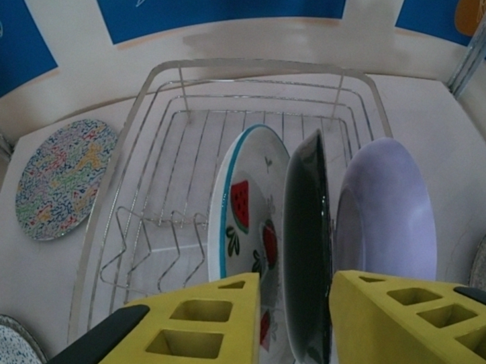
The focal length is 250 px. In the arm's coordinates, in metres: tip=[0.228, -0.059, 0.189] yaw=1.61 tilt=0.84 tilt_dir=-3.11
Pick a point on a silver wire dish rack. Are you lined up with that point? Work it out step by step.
Silver wire dish rack: at (82, 270)
Where the gripper would land if lowered vertically: (271, 304)
Gap right in the image ≈ -0.174 m
Gap up in the image ≈ 0.017 m
Image right, in the arm's axes = (cos(yaw), sin(yaw)) = (cos(1.61), sin(1.61)) = (-0.039, 0.999)
Image up, in the arm's axes = (-sin(yaw), cos(yaw)) = (-0.999, -0.039)
Move = gap right × image right + gap up × image up = -0.174 × (-0.039, 0.999) + 0.017 × (-0.999, -0.039) = (-0.010, -0.174) m
Goal = tip + move = (0.228, -0.059) + (-0.010, -0.174) = (0.218, -0.233) m
Distance to move = √((-0.010)² + (-0.174)²) = 0.174 m
Lined up (within 0.02 m)? 0.174 ≥ 0.02, so no
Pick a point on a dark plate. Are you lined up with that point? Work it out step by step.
Dark plate: at (314, 319)
Where the gripper would land if lowered vertically: (271, 304)
Gap right in the image ≈ 0.015 m
Gap up in the image ≈ -0.012 m
Image right, in the arm's axes = (cos(yaw), sin(yaw)) = (cos(1.61), sin(1.61)) = (-0.039, 0.999)
Image up, in the arm's axes = (-sin(yaw), cos(yaw)) = (-0.999, -0.039)
Move = gap right × image right + gap up × image up = 0.015 × (-0.039, 0.999) + (-0.012) × (-0.999, -0.039) = (0.011, 0.015) m
Goal = tip + move = (0.228, -0.059) + (0.011, 0.015) = (0.239, -0.044) m
Distance to move = √(0.011² + 0.015²) = 0.019 m
Lined up (within 0.02 m)? 0.019 < 0.02, so yes
